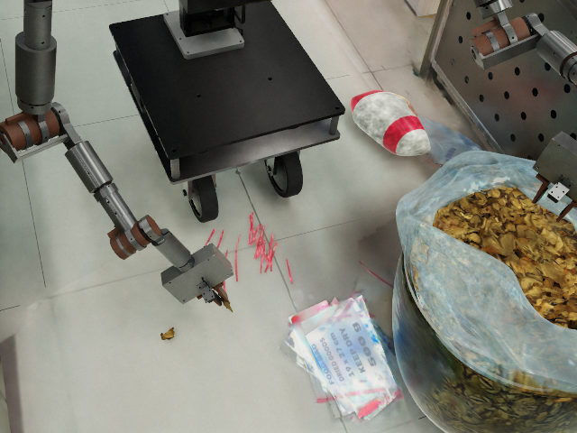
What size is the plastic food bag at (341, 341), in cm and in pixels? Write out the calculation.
True size ~ 25.2 cm
Edge pixels: (326, 311), (370, 398)
Apparent size = sqrt((370 - 326)**2 + (398 - 311)**2) = 97 px
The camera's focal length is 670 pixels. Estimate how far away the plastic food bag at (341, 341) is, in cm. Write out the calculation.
Depth = focal length * true size / apparent size = 670 * 25.2 / 97 = 174.1 cm
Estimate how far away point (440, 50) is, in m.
2.244
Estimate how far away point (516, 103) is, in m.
1.934
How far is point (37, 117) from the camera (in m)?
1.365
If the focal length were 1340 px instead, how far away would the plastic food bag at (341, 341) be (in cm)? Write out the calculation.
Depth = focal length * true size / apparent size = 1340 * 25.2 / 97 = 348.1 cm
